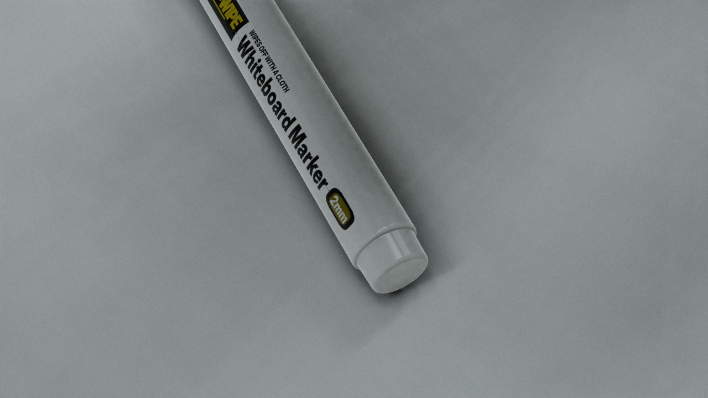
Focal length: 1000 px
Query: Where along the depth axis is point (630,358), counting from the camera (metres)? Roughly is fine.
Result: 0.20 m, roughly.
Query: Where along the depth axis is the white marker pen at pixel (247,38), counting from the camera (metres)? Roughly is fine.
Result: 0.22 m, roughly.
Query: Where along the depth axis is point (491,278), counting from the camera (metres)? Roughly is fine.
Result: 0.21 m, roughly.
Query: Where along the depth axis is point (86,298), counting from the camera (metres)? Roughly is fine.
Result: 0.20 m, roughly.
